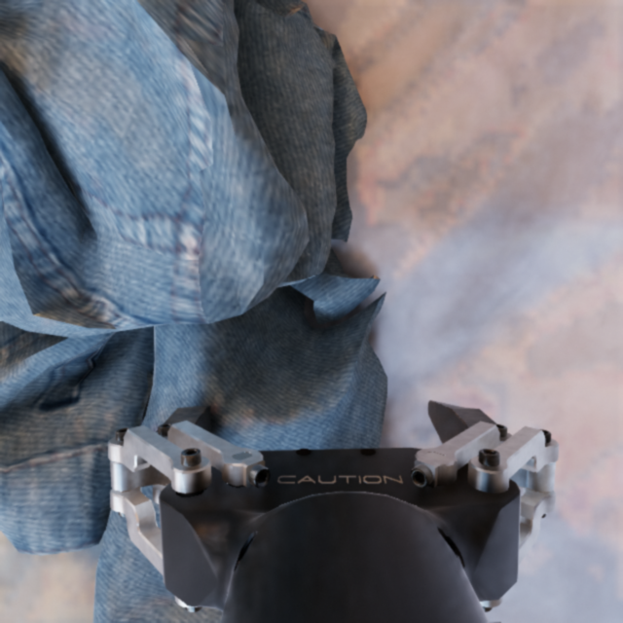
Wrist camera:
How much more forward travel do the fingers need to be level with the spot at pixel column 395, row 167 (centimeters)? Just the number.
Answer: 1.2
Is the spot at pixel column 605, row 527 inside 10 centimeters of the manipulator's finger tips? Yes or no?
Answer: no
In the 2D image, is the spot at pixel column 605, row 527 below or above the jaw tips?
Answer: below
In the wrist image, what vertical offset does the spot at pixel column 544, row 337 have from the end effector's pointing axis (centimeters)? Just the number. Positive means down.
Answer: -2.7
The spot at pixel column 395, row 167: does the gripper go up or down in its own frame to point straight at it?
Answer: up
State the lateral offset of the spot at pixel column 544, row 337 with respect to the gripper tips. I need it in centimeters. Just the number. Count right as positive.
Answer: 12.7
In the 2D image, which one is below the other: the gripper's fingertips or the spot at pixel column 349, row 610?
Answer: the spot at pixel column 349, row 610
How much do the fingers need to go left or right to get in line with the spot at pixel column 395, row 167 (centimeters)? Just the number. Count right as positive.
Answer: 3.6
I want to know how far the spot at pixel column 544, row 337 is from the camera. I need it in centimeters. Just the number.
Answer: 26.0
